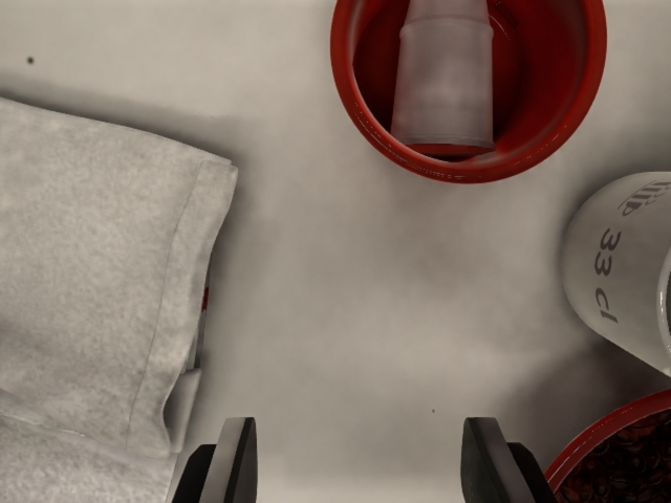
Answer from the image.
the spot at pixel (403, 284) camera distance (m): 0.307
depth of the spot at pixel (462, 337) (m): 0.310
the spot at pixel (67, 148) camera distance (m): 0.281
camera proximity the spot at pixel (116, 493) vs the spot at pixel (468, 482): spot at pixel (468, 482)
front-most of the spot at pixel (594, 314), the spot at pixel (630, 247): spot at pixel (630, 247)
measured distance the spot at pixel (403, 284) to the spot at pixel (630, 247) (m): 0.106
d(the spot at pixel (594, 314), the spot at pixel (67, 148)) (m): 0.235
